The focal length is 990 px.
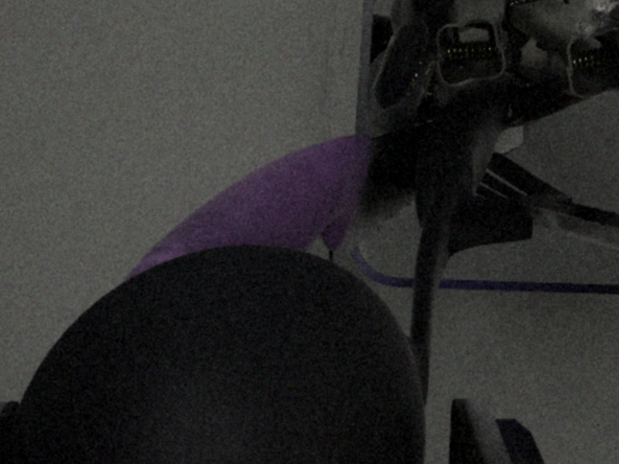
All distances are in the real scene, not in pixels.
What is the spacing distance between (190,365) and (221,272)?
0.02 meters

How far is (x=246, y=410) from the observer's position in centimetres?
16.4

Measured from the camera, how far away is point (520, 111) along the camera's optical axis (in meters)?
0.43

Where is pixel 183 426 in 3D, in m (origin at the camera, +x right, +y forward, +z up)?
(-0.021, 0.162, -0.032)

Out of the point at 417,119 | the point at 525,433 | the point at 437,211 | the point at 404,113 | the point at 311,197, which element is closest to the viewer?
the point at 525,433

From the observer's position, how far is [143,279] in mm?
175

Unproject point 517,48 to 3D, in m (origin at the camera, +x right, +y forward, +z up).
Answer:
(0.069, 0.330, 0.060)

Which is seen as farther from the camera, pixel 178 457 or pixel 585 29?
pixel 585 29

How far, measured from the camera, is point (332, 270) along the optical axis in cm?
18.9

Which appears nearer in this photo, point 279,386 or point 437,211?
point 279,386

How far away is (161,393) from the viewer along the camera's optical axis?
16.3cm

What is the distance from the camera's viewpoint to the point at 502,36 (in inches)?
10.13

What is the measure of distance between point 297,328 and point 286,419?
0.02 meters

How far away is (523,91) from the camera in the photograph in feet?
1.38

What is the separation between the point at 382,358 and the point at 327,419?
0.067 feet

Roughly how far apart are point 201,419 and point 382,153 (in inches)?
6.47

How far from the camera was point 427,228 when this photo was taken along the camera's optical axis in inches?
11.04
